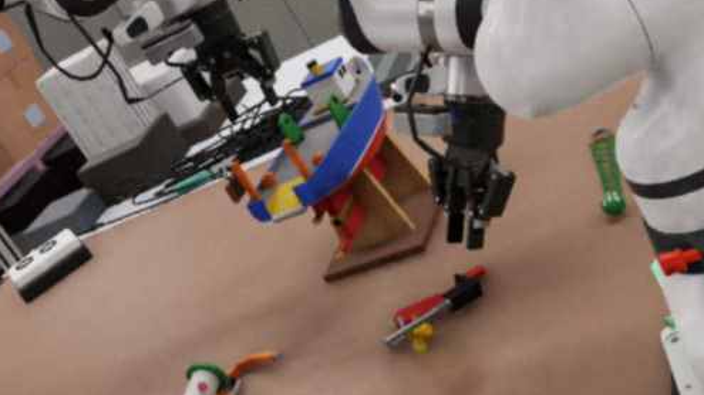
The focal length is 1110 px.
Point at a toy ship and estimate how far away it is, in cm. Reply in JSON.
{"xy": [373, 206], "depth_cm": 159.3}
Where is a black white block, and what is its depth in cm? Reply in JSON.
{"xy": [37, 280], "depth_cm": 234.5}
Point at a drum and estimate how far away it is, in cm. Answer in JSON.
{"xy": [206, 384], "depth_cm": 144.8}
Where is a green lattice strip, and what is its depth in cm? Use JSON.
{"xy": [613, 203], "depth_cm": 133.8}
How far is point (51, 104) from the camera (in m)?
2.654
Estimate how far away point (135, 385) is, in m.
1.683
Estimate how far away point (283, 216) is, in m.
1.445
